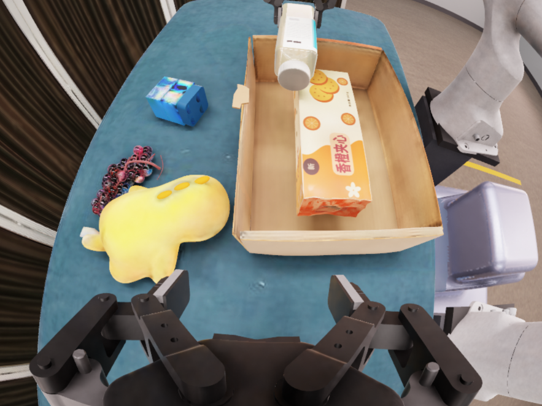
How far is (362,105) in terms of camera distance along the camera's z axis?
1.510 feet

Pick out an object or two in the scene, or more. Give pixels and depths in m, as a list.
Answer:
- blue box (172, 100): 0.379 m
- yellow plush toy (199, 202): 0.291 m

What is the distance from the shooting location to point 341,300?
0.383ft

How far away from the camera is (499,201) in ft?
1.203

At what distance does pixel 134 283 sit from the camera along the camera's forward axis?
33.1cm

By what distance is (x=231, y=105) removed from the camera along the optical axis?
45.3cm

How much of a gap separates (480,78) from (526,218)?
0.342 m

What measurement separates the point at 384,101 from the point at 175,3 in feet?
3.242

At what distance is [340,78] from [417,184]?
0.659 feet

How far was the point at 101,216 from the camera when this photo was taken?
281mm

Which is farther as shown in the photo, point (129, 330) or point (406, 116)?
point (406, 116)

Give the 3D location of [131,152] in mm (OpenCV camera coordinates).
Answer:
(-266, -96, 412)

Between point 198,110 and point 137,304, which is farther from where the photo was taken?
point 198,110

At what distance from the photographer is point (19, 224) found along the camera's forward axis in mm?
436

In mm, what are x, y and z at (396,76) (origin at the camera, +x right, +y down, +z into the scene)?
(223, -220, 356)

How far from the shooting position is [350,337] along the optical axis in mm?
69

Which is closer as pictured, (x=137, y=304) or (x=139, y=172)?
(x=137, y=304)

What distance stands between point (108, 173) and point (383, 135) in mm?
510
